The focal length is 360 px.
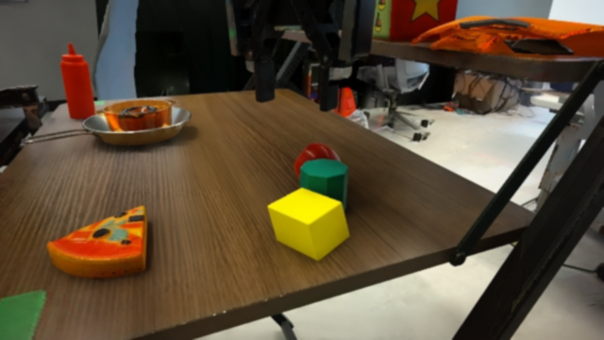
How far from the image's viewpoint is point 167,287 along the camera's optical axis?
0.22 metres

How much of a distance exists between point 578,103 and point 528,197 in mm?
1906

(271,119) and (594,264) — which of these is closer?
(271,119)

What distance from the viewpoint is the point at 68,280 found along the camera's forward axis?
22.9 centimetres

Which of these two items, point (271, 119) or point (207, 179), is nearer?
point (207, 179)

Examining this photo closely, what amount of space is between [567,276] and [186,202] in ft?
4.90

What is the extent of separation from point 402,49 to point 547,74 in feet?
0.48

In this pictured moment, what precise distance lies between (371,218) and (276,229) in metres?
0.09

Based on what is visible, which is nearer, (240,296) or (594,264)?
(240,296)

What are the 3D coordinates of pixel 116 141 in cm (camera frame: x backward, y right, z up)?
(-45.2, -23.2, 3.6)

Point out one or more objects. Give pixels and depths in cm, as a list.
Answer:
- red squeeze bottle (77, 110): 56.4 cm
- orange cloth (493, 30): 28.7 cm
- toy pizza slice (117, 246): 23.9 cm
- frying pan (124, 138): 44.5 cm

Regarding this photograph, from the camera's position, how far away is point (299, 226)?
24.9 centimetres

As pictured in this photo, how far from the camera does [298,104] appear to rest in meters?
0.69

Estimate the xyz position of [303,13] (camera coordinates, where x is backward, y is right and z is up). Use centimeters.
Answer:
(-28.6, 0.1, 12.4)

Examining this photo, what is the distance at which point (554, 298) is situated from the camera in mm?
1204

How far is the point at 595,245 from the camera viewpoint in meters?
1.49

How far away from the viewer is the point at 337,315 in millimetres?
1128

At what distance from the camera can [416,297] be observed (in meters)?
1.21
